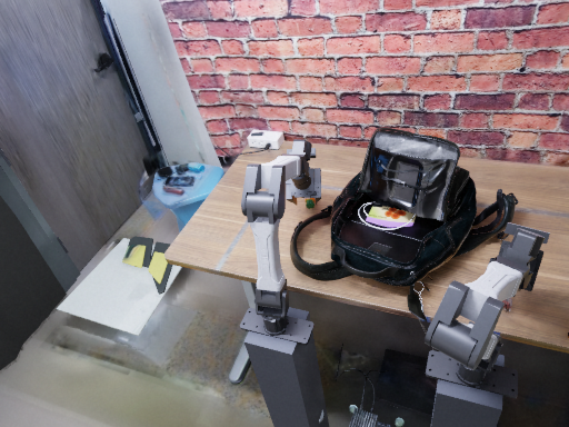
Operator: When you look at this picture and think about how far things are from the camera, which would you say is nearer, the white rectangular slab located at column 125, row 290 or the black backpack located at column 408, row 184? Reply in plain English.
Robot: Between the black backpack located at column 408, row 184 and the white rectangular slab located at column 125, row 290, the nearer to the camera turns out to be the black backpack.
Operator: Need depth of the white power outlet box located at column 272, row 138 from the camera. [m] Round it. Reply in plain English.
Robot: The estimated depth of the white power outlet box located at column 272, row 138 from the camera is 1.9 m.
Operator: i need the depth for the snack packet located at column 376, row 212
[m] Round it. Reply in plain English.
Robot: The estimated depth of the snack packet located at column 376, row 212 from the camera is 1.4 m.
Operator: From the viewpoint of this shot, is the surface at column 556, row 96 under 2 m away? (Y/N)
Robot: Y
